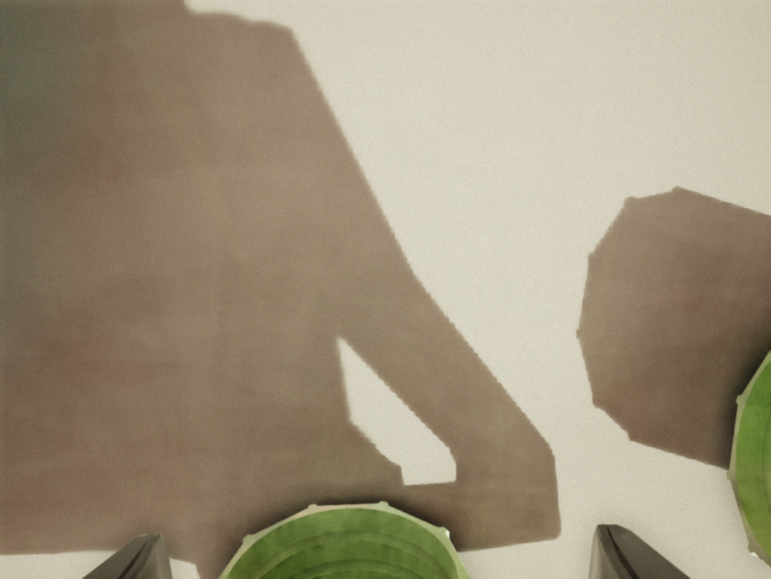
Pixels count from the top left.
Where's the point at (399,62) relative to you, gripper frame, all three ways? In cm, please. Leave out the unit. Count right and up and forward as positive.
[0.3, 5.9, 2.3]
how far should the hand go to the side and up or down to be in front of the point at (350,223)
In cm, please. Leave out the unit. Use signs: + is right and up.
[-0.3, 4.0]
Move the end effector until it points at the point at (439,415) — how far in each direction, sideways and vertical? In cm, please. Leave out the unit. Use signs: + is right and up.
[0.9, 1.4]
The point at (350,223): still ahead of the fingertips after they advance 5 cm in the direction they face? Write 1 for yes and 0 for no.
0
